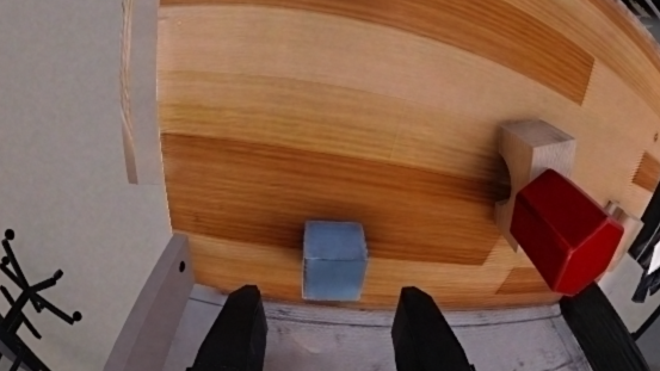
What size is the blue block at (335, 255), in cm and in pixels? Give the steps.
Real size ≈ 4.0 cm
Opposite edges: (334, 300), (337, 222)
Apparent size = √((337 − 334)² + (300 − 222)²) = 78 px
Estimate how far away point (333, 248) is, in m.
0.13
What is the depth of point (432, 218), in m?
0.15
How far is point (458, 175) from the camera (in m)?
0.14
